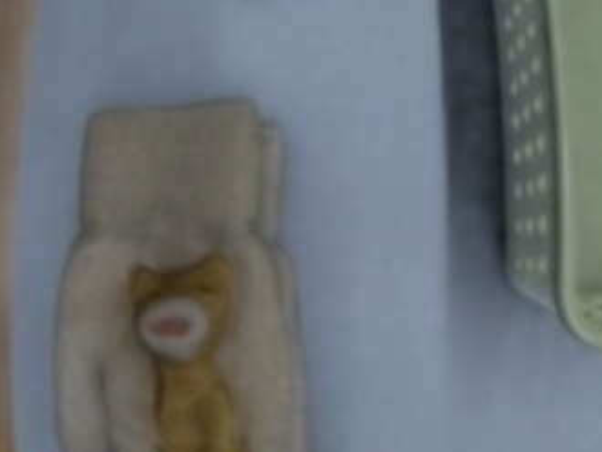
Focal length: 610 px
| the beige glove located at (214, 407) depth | 0.216 m. |
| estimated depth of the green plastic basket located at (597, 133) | 0.260 m. |
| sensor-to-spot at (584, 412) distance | 0.255 m. |
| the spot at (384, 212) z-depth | 0.262 m. |
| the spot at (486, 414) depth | 0.256 m. |
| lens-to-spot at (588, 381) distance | 0.256 m. |
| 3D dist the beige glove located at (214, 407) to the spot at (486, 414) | 0.123 m. |
